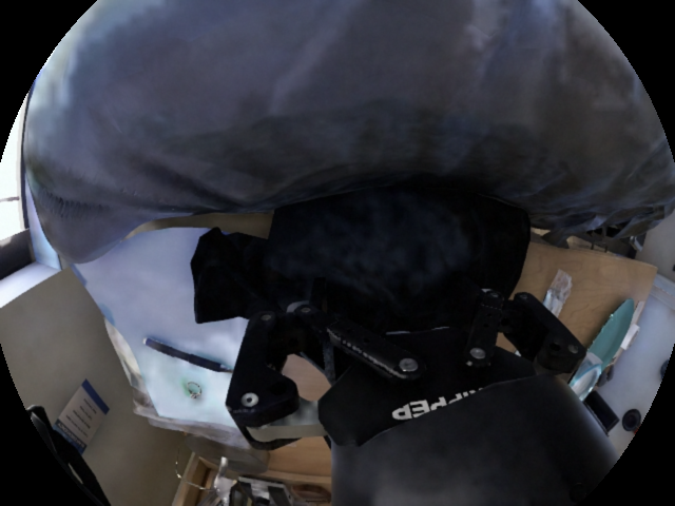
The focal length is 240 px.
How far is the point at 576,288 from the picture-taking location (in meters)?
0.224

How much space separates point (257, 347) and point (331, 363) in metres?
0.031

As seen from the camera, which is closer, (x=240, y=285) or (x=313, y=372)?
(x=240, y=285)

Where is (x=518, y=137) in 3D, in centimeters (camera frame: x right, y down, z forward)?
(8.7, -5.6, 8.3)

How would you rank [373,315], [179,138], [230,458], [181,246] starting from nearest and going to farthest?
[179,138], [373,315], [181,246], [230,458]

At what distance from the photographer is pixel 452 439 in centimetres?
2.9

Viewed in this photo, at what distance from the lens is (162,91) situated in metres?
0.057

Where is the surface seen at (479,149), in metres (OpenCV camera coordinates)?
(0.071, -0.052, 0.098)

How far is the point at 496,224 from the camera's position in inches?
6.71

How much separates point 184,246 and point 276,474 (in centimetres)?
54.1

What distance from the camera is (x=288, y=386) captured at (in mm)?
66

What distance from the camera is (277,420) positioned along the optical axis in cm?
6.2

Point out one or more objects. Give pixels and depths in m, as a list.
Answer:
- pen (210, 364): 0.219 m
- teal plate (594, 344): 0.265 m
- wrapped utensil pack (559, 295): 0.220 m

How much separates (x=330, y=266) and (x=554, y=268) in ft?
0.923

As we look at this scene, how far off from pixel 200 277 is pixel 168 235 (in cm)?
5.5

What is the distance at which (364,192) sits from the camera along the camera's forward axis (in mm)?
158

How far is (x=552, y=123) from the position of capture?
2.67 inches

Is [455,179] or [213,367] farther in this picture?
[213,367]
